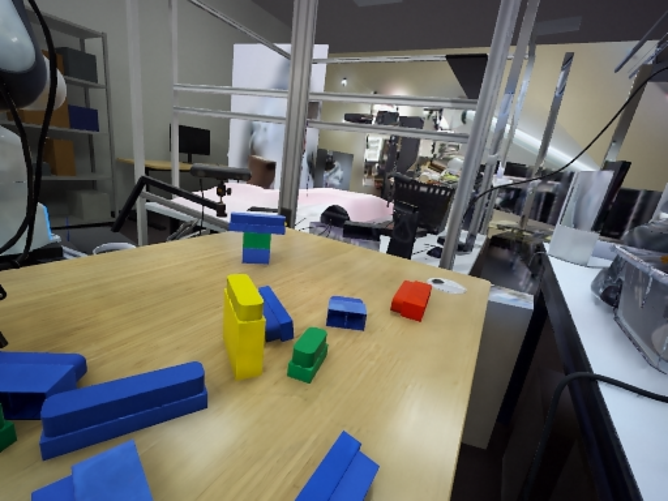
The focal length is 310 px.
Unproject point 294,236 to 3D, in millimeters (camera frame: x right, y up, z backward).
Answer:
(-131, 45, -1028)

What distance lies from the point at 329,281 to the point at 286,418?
390 mm

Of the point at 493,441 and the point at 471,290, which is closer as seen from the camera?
the point at 471,290

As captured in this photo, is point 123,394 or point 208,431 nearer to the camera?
point 123,394

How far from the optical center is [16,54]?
0.260 metres

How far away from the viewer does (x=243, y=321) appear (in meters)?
0.346

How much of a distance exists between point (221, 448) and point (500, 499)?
1.240 metres

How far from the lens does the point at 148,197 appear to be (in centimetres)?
166.0

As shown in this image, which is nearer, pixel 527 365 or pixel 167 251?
pixel 167 251

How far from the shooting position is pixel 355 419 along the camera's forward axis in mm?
332

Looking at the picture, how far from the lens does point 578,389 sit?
18.44 inches

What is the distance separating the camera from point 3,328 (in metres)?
0.401

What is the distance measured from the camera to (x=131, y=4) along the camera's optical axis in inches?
57.14

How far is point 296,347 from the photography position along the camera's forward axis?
1.227 ft

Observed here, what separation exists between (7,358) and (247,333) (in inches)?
9.18

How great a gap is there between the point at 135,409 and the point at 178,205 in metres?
1.452

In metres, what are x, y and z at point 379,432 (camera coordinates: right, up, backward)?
(0.046, -0.187, -0.319)
